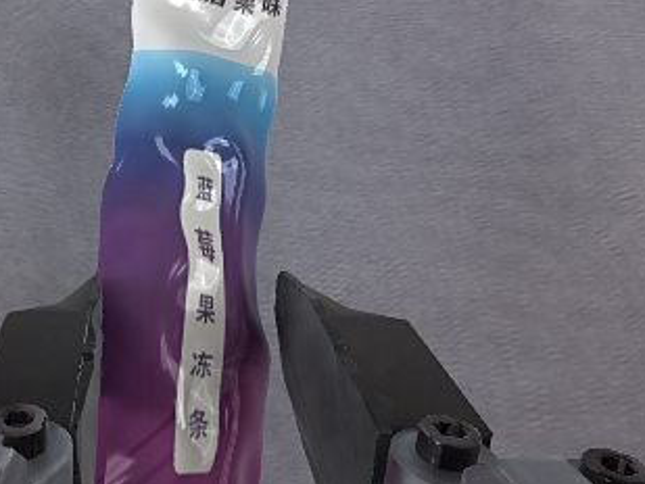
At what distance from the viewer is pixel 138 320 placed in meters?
0.11

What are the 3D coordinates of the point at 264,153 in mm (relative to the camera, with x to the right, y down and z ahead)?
(-12, -17, 138)

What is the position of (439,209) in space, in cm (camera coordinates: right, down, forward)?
(3.2, -1.0, 22.8)

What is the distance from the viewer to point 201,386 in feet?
0.37

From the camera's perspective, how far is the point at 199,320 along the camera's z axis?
4.56 inches

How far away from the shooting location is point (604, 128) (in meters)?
0.25

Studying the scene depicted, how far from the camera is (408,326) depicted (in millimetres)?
100

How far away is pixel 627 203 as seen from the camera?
246mm

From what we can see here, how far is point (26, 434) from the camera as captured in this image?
0.196 feet

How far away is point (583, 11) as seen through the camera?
10.22 inches

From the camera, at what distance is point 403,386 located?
0.08 m

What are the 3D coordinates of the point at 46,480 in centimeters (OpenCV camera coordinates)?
(-2.4, 2.1, 5.9)
